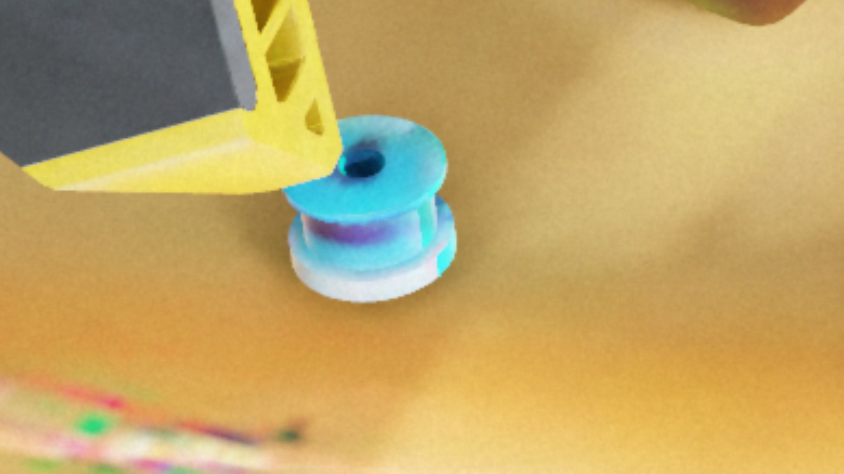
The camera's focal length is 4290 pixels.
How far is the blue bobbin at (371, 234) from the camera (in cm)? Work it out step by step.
Physical span ≈ 2.8 cm
Opposite edges: (356, 117), (380, 300)
Apparent span = √((380 - 356)² + (300 - 117)²) = 185 px
Depth = focal length · physical span / apparent span = 4290 · 2.8 / 185 = 64.9 cm
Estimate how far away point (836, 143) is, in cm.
62.1
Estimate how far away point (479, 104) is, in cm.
64.2
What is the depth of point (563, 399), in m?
0.58
